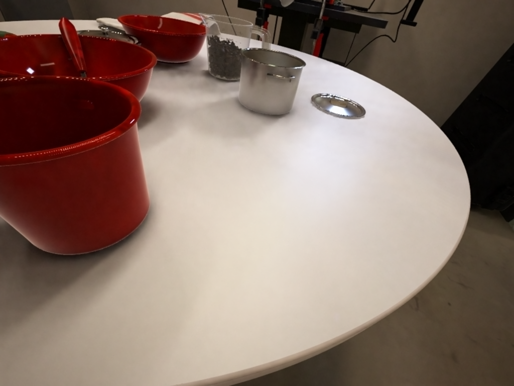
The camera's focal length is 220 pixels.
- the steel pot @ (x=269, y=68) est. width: 8.5 centimetres
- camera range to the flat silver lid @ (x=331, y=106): 39.1 centimetres
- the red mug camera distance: 15.2 centimetres
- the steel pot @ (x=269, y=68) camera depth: 29.1 centimetres
